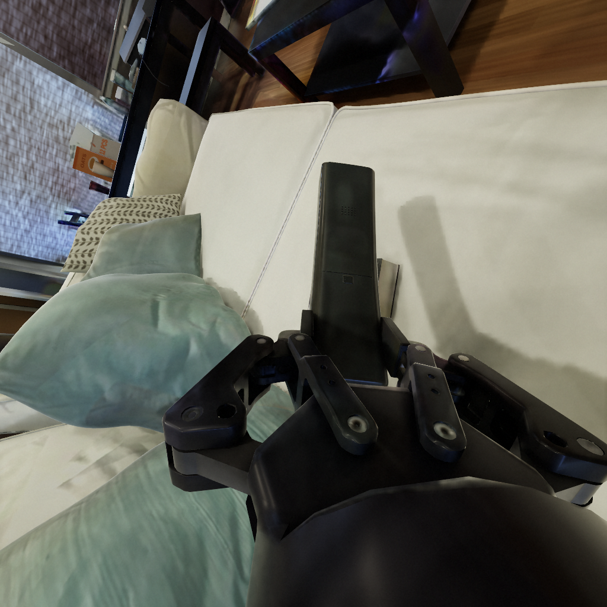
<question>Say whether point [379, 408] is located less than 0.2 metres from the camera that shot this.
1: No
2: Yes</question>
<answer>2</answer>
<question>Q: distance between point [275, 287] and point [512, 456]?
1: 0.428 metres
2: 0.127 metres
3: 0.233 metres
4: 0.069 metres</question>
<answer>1</answer>
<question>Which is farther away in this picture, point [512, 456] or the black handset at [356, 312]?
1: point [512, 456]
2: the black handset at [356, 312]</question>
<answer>2</answer>
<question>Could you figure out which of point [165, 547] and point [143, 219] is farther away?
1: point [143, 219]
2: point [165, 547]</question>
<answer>1</answer>
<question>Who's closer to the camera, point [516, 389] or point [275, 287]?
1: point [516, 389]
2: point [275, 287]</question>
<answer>1</answer>
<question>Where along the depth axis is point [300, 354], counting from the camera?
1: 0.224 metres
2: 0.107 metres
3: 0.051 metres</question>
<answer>2</answer>
